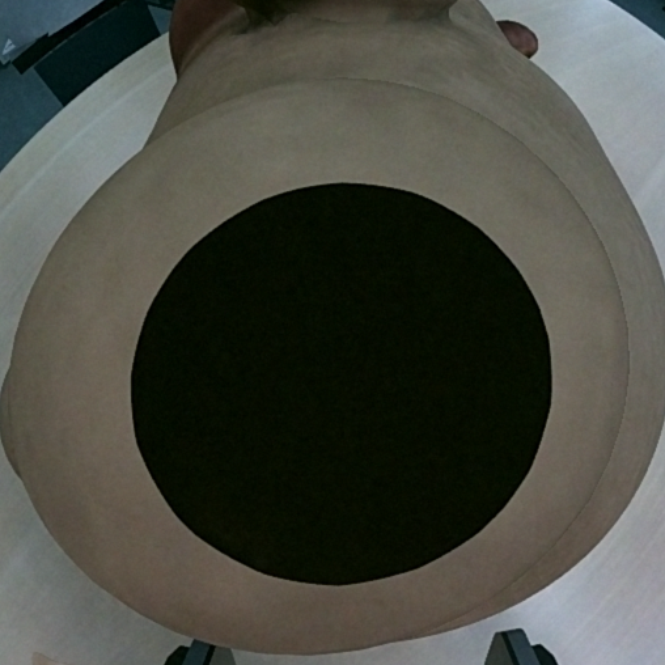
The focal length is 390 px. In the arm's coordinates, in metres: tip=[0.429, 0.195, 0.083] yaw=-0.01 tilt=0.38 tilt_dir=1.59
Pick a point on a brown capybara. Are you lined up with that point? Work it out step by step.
Brown capybara: at (289, 399)
Going straight down, the gripper lands at: (360, 597)
Offset right in the image: about -0.027 m
Offset up in the image: about 0.076 m
Image right, in the arm's axes = (cos(yaw), sin(yaw)) = (cos(-0.01), sin(-0.01)) = (1.000, -0.010)
Image up, in the arm's axes = (-sin(yaw), cos(yaw)) = (0.010, 1.000)
Move = offset right * image right + offset up * image up = -0.027 * (1.000, -0.010) + 0.076 * (0.010, 1.000) = (-0.026, 0.076) m
Target = tip + move = (0.429, 0.195) + (-0.026, 0.076) = (0.403, 0.271) m
Distance to move = sqrt((-0.026)^2 + 0.076^2) = 0.080 m
Lined up (within 0.02 m)? 0.080 >= 0.02, so no
